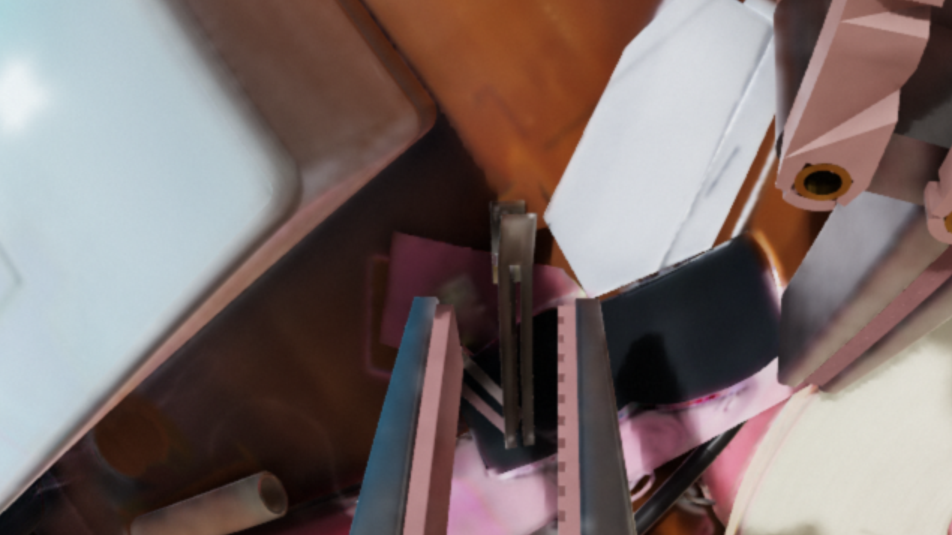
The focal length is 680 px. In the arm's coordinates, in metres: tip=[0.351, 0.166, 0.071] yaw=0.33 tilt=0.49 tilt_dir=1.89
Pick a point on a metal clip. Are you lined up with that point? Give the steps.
Metal clip: at (508, 252)
Where the gripper would land: (517, 281)
Gap right in the image ≈ -0.001 m
Gap up in the image ≈ 0.009 m
Image right, in the arm's axes = (cos(yaw), sin(yaw)) = (cos(0.33), sin(0.33)) = (0.946, 0.324)
Image up, in the arm's axes = (-sin(yaw), cos(yaw)) = (-0.324, 0.946)
Move = gap right × image right + gap up × image up = -0.001 × (0.946, 0.324) + 0.009 × (-0.324, 0.946) = (-0.004, 0.008) m
New position = tip + move = (0.351, 0.166) + (-0.004, 0.008) = (0.347, 0.174) m
Distance to move = √((-0.004)² + 0.008²) = 0.009 m
Lined up (within 0.02 m)? 0.009 < 0.02, so yes
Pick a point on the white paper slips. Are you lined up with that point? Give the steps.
White paper slips: at (652, 111)
Where the gripper would land: (517, 281)
Gap right in the image ≈ 0.032 m
Gap up in the image ≈ 0.040 m
Image right, in the arm's axes = (cos(yaw), sin(yaw)) = (cos(0.33), sin(0.33)) = (0.946, 0.324)
Image up, in the arm's axes = (-sin(yaw), cos(yaw)) = (-0.324, 0.946)
Move = gap right × image right + gap up × image up = 0.032 × (0.946, 0.324) + 0.040 × (-0.324, 0.946) = (0.017, 0.048) m
New position = tip + move = (0.351, 0.166) + (0.017, 0.048) = (0.368, 0.214) m
Distance to move = √(0.017² + 0.048²) = 0.051 m
Lined up (within 0.02 m)? 0.051 ≥ 0.02, so no
